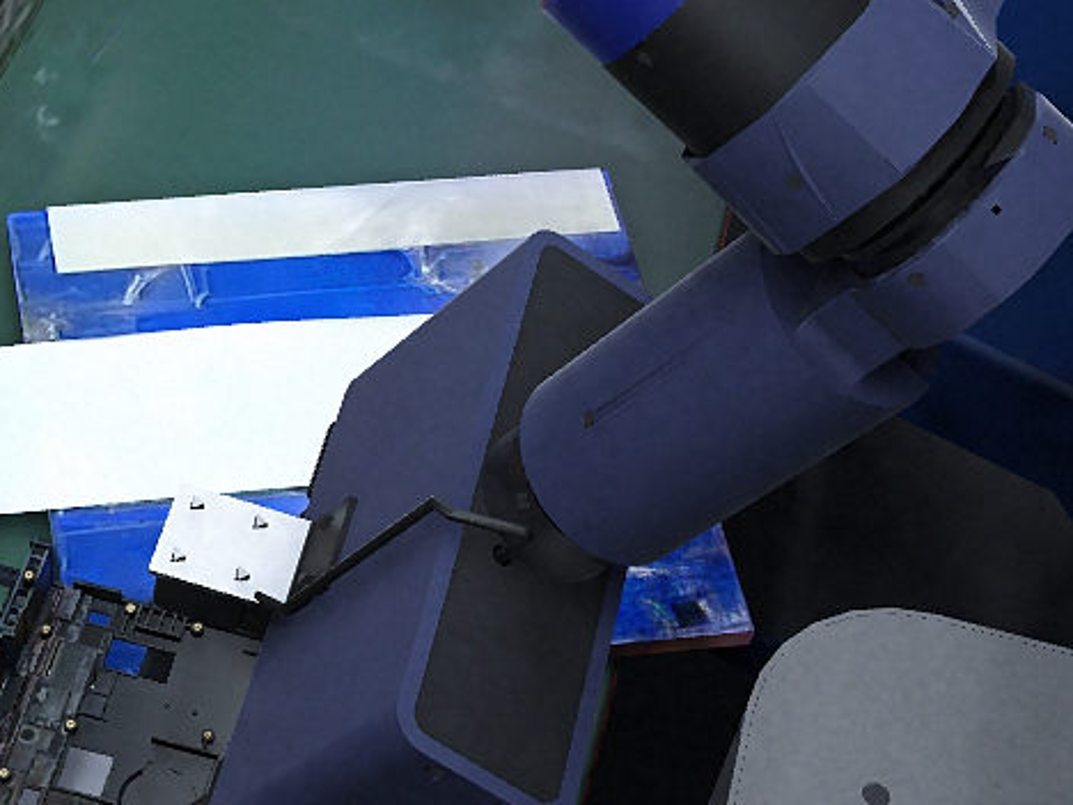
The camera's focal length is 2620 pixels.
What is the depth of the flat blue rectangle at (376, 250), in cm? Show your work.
Real size ~ 20.6 cm
Endpoints: (14, 277), (625, 232)
Size in pixels = sqrt((625 - 14)**2 + (277 - 232)**2) = 613 px
Distance from the camera = focal length * real size / size in pixels = 2620 * 20.6 / 613 = 88.0 cm
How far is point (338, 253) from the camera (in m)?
0.869
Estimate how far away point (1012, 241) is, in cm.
47.0
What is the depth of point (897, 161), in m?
0.464
